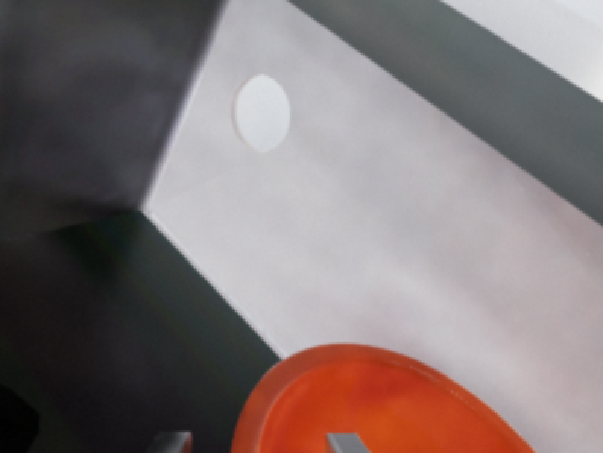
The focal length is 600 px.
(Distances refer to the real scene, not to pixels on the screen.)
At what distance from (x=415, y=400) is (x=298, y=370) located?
0.051 metres

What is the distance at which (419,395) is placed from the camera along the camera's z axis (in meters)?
0.199

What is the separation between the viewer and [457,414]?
198mm

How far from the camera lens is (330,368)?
0.184 metres

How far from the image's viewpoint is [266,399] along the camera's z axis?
0.156 meters

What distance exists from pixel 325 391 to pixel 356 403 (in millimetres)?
15

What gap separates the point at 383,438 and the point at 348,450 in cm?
9.3

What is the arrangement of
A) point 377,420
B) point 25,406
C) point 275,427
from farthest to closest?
point 377,420 > point 275,427 > point 25,406

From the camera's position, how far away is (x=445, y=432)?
20.1 cm

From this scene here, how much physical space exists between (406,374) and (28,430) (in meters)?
0.189

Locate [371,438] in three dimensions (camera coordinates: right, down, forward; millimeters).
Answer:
(23, 71, 203)

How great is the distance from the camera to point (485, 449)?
0.196 meters

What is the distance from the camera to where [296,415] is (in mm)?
186

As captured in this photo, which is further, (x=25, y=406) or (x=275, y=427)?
(x=275, y=427)

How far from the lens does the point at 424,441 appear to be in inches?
7.99

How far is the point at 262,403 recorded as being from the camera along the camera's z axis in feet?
0.506

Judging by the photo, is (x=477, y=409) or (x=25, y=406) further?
(x=477, y=409)

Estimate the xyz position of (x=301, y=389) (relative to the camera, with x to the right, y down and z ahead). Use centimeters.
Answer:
(0.0, 4.9, 18.0)

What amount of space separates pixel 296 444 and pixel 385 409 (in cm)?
3.2

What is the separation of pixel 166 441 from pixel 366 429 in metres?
0.099

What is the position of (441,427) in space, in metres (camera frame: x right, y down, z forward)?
(0.046, 0.066, 0.201)

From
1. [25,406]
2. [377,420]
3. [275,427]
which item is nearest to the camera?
[25,406]
